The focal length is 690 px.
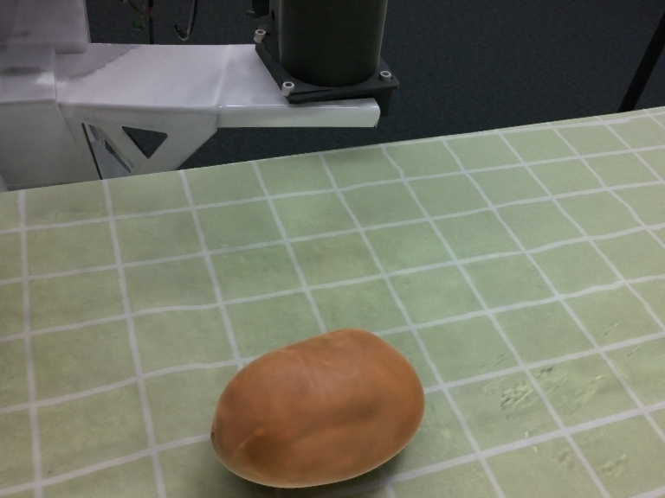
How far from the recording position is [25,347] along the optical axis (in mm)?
333

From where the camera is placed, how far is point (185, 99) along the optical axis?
0.485 meters

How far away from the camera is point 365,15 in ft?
1.430

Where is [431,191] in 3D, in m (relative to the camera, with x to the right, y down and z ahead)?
(0.066, -0.038, 0.460)

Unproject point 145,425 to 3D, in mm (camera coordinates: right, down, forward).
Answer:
(-84, 79, 308)

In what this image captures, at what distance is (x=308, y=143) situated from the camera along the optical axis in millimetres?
1729

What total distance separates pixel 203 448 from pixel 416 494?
0.096 metres

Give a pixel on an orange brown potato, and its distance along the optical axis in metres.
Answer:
(287, 392), 0.262 metres

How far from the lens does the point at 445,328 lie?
37.5 centimetres

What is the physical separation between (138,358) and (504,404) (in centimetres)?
18.1

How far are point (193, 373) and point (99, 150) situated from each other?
410 millimetres

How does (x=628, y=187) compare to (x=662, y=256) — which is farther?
(x=628, y=187)

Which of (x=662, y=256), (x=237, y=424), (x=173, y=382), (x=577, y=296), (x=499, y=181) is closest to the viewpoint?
(x=237, y=424)

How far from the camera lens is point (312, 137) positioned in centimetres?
174.7

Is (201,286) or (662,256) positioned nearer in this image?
(201,286)

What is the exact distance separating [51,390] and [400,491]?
16.6 cm

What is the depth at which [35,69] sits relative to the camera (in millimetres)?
610

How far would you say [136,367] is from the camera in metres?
0.331
